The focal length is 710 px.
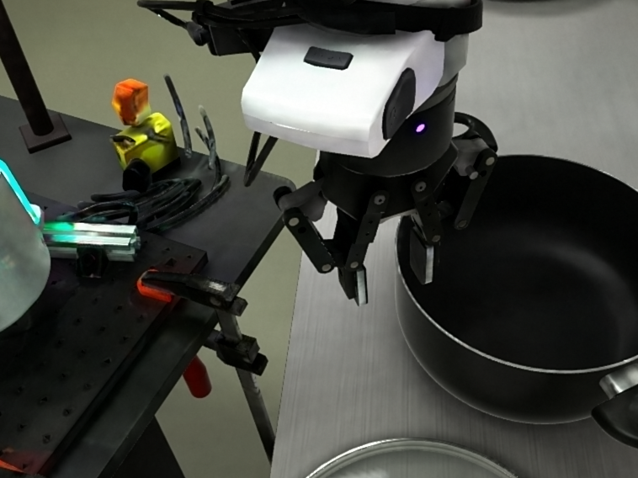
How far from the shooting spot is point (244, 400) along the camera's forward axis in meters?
1.673

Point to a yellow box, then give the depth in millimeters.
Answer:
(151, 146), 765 millimeters

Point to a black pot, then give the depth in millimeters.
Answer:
[561,326], 652 millimeters

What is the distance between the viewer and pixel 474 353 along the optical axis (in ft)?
1.718

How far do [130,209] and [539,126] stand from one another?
49.2cm

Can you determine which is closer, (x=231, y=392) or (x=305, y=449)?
(x=305, y=449)

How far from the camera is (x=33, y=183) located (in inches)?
31.67

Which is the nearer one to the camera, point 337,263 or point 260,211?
point 337,263

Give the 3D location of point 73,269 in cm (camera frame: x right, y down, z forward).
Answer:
(-23.5, 2.9, 69.6)

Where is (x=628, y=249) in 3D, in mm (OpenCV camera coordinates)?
(295, 10, 662)

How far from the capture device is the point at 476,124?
0.696 metres

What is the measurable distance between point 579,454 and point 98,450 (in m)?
0.387

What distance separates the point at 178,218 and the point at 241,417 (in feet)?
3.283

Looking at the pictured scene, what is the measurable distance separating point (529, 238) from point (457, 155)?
0.346 metres

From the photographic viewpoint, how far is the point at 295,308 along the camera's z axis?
0.693 meters

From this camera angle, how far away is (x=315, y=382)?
635 millimetres

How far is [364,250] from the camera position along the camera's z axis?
43.1 cm

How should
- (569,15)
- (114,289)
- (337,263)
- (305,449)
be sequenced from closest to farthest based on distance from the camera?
(337,263)
(305,449)
(114,289)
(569,15)

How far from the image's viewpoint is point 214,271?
0.699 metres
